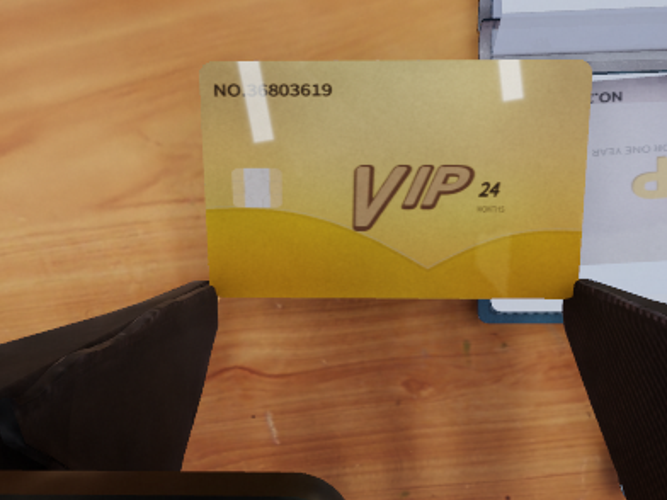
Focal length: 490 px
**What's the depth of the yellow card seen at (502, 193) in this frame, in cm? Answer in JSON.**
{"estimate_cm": 10.7}

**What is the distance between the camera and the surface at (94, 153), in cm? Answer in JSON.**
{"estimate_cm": 15.9}

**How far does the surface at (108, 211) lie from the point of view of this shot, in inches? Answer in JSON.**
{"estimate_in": 6.4}

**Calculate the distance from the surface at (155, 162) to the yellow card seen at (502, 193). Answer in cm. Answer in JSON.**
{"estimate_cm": 10.8}

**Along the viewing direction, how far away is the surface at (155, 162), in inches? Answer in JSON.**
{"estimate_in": 6.2}

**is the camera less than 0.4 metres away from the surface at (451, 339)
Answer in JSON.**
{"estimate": true}

